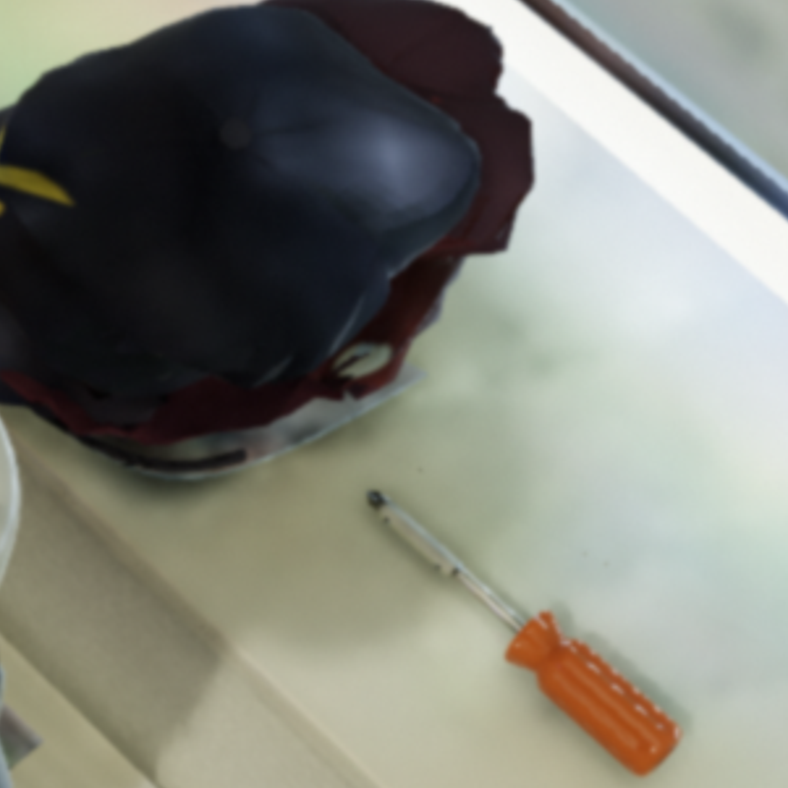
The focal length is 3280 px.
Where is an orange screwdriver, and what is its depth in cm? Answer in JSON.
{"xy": [608, 723], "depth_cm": 148.1}
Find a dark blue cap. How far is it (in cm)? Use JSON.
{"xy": [284, 208], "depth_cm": 142.0}
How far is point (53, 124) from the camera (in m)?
1.45
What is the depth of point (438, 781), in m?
1.48
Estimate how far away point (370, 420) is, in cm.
156.7
